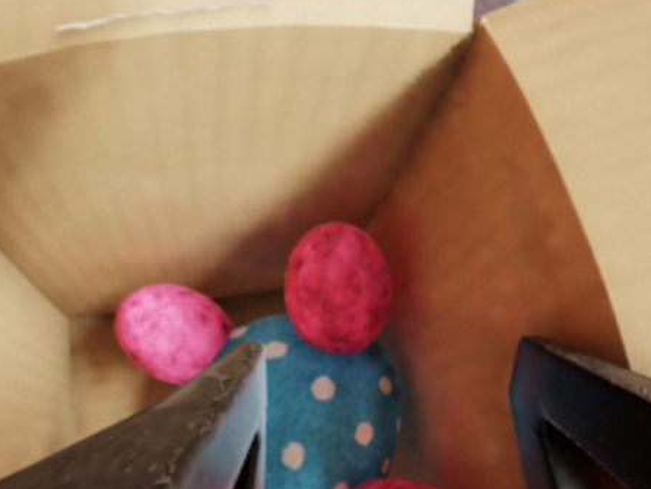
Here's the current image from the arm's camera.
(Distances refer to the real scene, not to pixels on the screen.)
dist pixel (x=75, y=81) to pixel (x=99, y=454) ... 74 mm
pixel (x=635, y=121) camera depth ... 72 mm
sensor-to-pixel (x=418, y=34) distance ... 93 mm
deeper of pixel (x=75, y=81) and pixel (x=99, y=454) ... pixel (x=75, y=81)
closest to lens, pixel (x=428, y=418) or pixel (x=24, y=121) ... pixel (x=24, y=121)
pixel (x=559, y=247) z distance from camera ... 79 mm
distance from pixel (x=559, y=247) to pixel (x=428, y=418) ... 83 mm
